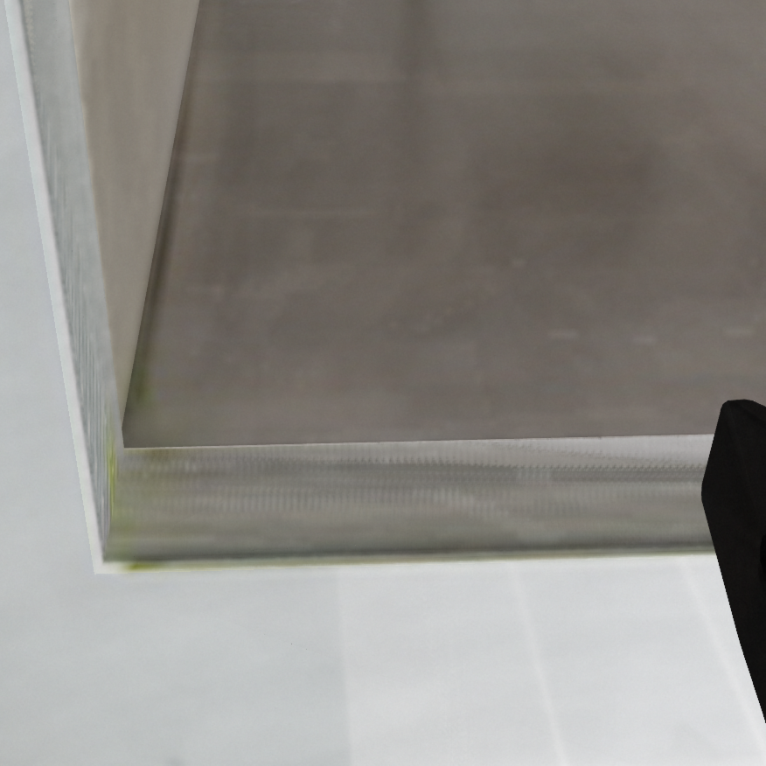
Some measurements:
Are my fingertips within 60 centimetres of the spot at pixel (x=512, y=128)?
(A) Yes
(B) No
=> (A)
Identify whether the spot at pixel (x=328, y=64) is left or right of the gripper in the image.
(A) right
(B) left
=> (A)
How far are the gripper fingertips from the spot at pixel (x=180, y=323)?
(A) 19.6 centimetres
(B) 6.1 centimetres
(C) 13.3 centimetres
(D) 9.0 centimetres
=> (A)
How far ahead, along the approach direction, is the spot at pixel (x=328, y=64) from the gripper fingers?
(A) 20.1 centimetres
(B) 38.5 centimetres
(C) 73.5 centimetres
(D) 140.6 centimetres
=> (B)
